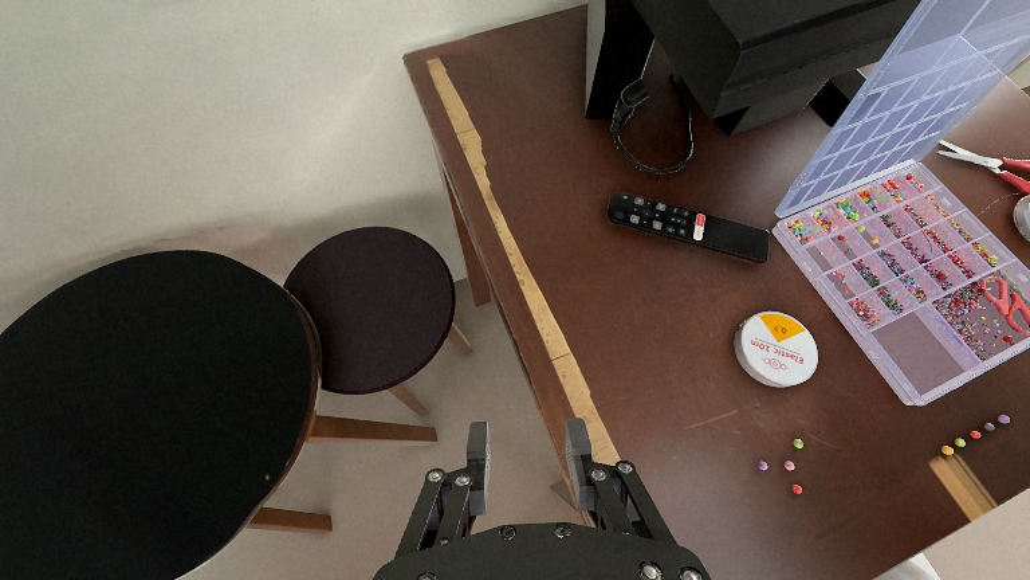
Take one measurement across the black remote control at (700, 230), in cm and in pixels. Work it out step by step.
Physical size ≈ 16.1 cm
Edge pixels: (608, 205), (768, 249)
Size in pixels = √((768 - 608)² + (249 - 205)²) = 166 px
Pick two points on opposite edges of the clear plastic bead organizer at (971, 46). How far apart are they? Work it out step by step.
Physical size ≈ 29.2 cm
Edge pixels: (901, 28), (901, 401)
Size in pixels = 401 - 28 = 373 px
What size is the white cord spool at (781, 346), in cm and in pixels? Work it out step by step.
Physical size ≈ 6.8 cm
Edge pixels: (743, 366), (809, 333)
Size in pixels = √((809 - 743)² + (366 - 333)²) = 74 px
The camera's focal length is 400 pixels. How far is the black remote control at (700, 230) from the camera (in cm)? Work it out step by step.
Distance from the camera = focal length × physical size / size in pixels = 400 × 16.1 / 166 = 38.8 cm
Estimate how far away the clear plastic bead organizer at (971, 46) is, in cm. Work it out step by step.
Distance from the camera = focal length × physical size / size in pixels = 400 × 29.2 / 373 = 31.3 cm
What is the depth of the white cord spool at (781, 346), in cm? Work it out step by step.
Distance from the camera = focal length × physical size / size in pixels = 400 × 6.8 / 74 = 36.8 cm
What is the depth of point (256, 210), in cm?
68.6
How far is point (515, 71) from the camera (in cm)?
50.0
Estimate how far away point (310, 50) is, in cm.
49.0
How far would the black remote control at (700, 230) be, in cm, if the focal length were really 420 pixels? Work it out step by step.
Distance from the camera = focal length × physical size / size in pixels = 420 × 16.1 / 166 = 40.7 cm
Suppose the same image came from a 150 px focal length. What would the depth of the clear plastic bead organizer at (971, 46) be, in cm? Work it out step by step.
Distance from the camera = focal length × physical size / size in pixels = 150 × 29.2 / 373 = 11.7 cm
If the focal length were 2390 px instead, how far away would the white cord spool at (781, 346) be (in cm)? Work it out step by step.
Distance from the camera = focal length × physical size / size in pixels = 2390 × 6.8 / 74 = 219.6 cm
